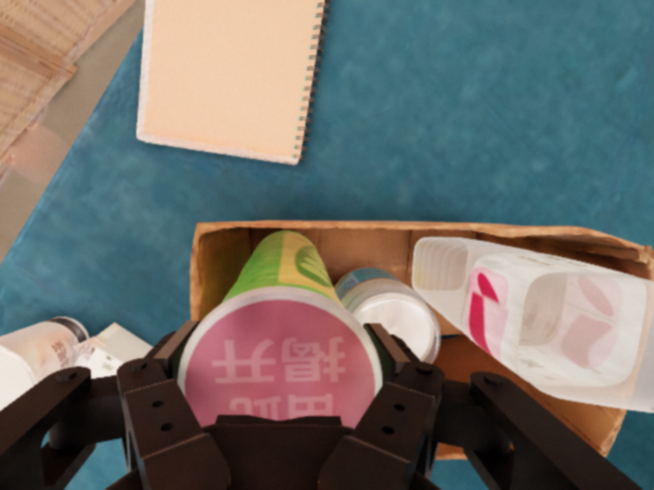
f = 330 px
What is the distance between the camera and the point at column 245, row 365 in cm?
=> 10.6 centimetres.
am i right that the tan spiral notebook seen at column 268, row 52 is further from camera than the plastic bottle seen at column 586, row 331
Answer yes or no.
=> Yes.
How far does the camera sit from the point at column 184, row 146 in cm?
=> 29.0 centimetres.
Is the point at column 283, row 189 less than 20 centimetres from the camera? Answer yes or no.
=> No.
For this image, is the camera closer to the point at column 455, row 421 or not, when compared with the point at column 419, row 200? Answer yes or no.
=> Yes.
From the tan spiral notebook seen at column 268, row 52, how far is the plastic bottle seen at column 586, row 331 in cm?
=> 28.8 centimetres.
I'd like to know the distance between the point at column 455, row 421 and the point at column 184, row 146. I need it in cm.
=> 29.2 centimetres.
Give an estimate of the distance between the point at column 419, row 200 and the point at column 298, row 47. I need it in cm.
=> 17.5 centimetres.
